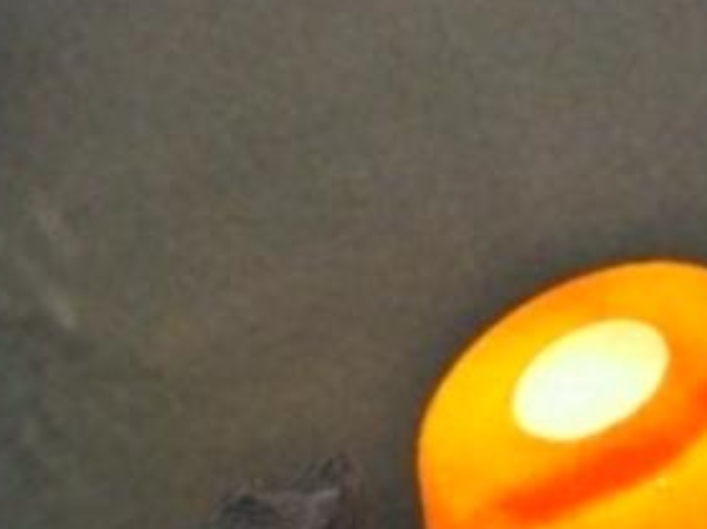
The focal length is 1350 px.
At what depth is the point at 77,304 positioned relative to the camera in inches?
6.42

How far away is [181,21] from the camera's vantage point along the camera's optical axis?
0.514ft

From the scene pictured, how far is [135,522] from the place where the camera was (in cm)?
16.6

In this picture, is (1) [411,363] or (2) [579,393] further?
(1) [411,363]

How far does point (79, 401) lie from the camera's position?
0.540 ft

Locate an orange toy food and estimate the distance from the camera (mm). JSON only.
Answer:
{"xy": [591, 527], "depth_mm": 120}

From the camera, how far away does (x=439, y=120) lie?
15.4cm

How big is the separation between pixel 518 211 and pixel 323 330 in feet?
0.087

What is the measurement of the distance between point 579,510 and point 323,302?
0.158 ft

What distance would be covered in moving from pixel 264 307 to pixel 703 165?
53 mm

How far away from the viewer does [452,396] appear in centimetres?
14.2

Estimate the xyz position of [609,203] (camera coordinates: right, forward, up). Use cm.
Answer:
(2.9, 15.2, 0.7)

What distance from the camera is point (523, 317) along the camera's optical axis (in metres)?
0.147

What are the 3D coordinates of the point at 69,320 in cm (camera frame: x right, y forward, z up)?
(-3.3, 16.3, -0.7)

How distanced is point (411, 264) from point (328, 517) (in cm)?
4.0

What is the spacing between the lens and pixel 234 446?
16.3cm
